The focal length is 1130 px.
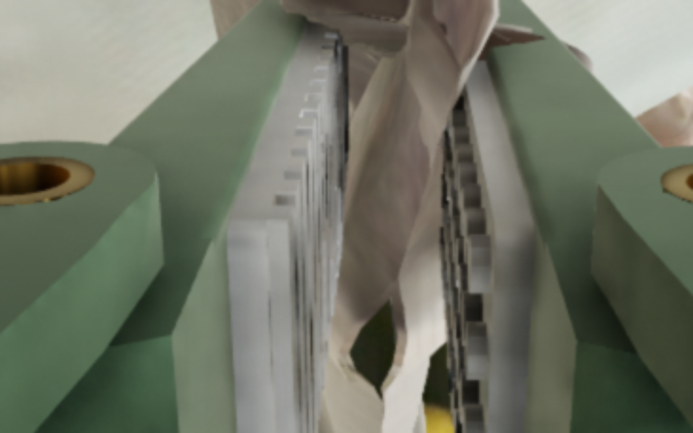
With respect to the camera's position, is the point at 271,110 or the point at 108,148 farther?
the point at 271,110

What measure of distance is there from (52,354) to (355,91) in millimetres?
98

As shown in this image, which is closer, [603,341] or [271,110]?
[603,341]

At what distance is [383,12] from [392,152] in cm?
1.5

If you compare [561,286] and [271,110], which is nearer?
[561,286]

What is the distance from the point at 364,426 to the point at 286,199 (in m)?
0.088

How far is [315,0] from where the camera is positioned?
9.6 centimetres

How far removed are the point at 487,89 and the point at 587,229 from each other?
0.099ft

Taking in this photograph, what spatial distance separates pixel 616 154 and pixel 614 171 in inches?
0.70

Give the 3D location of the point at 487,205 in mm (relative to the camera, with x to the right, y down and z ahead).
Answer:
(8, -1, 61)

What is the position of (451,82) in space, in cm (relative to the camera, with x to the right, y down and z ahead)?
(0.8, -1.0, 8.0)

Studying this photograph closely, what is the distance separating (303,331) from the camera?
0.217 ft

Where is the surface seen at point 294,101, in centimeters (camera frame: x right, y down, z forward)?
(-0.4, -0.8, 7.8)

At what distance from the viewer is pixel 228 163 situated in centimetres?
6.2

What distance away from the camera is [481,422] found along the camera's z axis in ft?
0.201

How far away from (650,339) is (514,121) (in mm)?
33

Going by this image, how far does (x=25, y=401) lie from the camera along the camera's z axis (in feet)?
0.113

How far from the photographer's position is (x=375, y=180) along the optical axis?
10.4 cm

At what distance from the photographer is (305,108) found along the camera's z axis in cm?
7.6

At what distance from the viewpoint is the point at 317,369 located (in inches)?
3.09

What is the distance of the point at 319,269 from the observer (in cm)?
7.8
